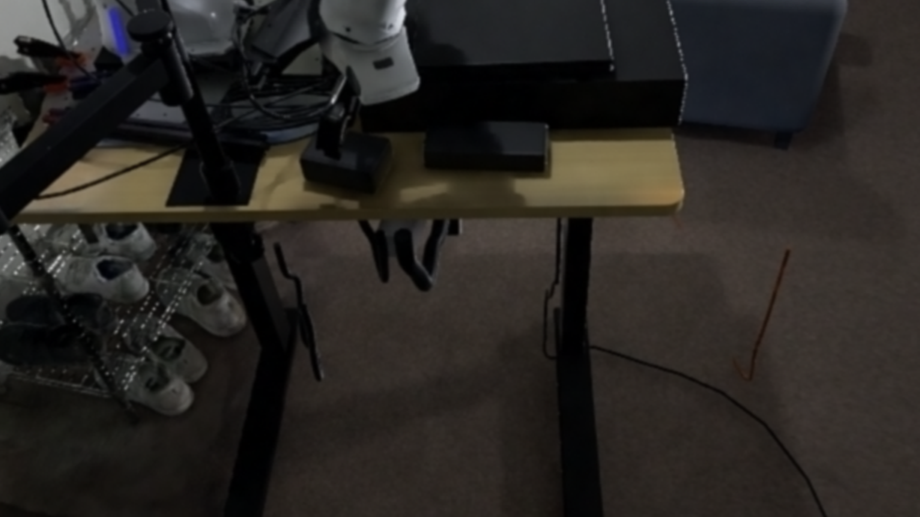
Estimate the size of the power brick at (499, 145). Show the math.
Actual size ≈ 15.9 cm
Endpoints: (424, 144), (546, 147)
Size in the image = √((546 - 424)² + (147 - 144)²) = 122 px
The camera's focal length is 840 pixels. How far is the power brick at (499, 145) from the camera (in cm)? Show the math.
Distance from the camera = focal length × actual size / size in the image = 840 × 15.9 / 122 = 109.5 cm
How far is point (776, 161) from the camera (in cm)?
262.4
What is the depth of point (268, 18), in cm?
90.4
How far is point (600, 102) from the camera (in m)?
1.114
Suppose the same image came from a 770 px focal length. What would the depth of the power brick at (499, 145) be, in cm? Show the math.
Distance from the camera = focal length × actual size / size in the image = 770 × 15.9 / 122 = 100.4 cm
